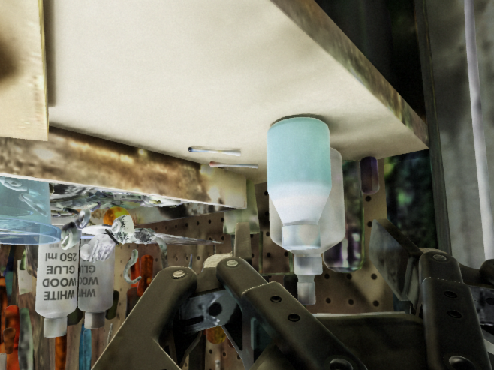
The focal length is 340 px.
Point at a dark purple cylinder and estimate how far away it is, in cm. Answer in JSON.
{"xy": [368, 177], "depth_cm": 28.4}
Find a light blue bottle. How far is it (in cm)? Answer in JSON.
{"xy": [296, 195], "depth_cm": 20.3}
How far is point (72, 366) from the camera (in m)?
0.714
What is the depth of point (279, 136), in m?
0.208
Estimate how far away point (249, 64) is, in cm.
15.3
